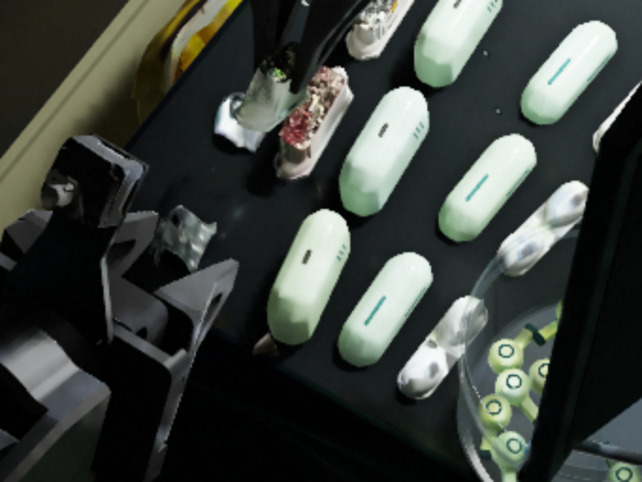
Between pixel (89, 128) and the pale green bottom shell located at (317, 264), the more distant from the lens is pixel (89, 128).
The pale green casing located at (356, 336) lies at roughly 1.56 m from the camera.
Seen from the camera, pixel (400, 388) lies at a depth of 1.56 m.
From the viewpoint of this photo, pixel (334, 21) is 1.48 m away.
